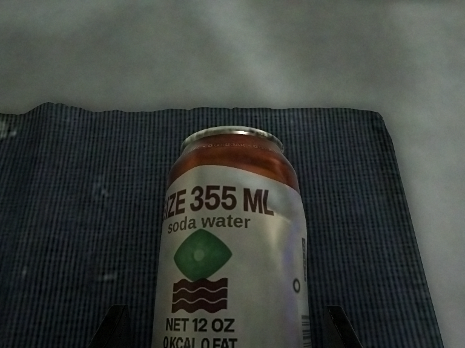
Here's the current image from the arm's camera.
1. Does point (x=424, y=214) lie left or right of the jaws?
right
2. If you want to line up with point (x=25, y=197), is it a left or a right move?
left
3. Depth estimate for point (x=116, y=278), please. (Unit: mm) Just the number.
184
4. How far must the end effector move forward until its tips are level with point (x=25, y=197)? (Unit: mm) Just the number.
49
